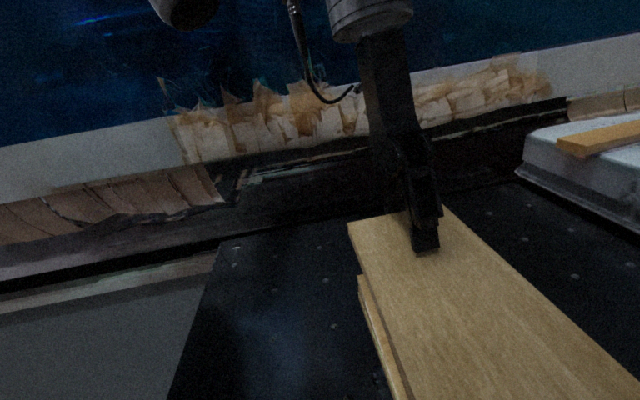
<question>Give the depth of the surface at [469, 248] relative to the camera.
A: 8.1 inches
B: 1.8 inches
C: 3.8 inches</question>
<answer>A: 8.1 inches</answer>
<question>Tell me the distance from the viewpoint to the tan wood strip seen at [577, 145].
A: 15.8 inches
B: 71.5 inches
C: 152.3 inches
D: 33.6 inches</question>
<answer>A: 15.8 inches</answer>
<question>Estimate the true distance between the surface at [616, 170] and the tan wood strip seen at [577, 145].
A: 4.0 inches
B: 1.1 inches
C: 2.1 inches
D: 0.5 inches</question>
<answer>C: 2.1 inches</answer>
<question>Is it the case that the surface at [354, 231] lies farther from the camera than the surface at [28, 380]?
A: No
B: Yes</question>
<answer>A: No</answer>
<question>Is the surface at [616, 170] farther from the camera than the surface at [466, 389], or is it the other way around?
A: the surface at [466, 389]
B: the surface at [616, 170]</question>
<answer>B: the surface at [616, 170]</answer>
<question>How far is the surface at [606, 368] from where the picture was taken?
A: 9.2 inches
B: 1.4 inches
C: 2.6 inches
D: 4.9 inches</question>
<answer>D: 4.9 inches</answer>
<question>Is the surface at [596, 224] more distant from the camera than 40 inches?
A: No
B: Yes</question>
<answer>A: No</answer>
